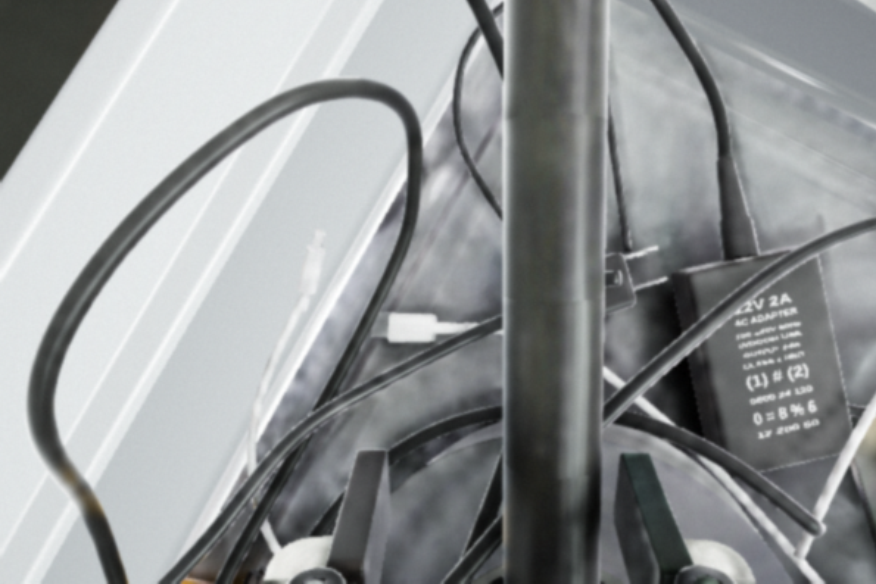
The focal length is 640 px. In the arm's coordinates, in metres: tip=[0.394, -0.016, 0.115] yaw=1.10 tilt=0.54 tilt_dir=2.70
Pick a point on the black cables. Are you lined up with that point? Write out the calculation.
Black cables: at (791, 408)
Spot straight below the gripper: (494, 449)
Gap right in the image ≈ 0.111 m
Gap up in the image ≈ 0.011 m
Image right, in the arm's axes = (cos(yaw), sin(yaw)) = (cos(1.10), sin(1.10)) = (0.454, 0.891)
Image up, in the arm's axes = (-sin(yaw), cos(yaw)) = (-0.891, 0.454)
Move = gap right × image right + gap up × image up = 0.111 × (0.454, 0.891) + 0.011 × (-0.891, 0.454) = (0.041, 0.104) m
New position = tip + move = (0.394, -0.016) + (0.041, 0.104) = (0.435, 0.088) m
Length of the move = √(0.041² + 0.104²) = 0.112 m
Lined up (within 0.02 m)? 0.112 ≥ 0.02, so no
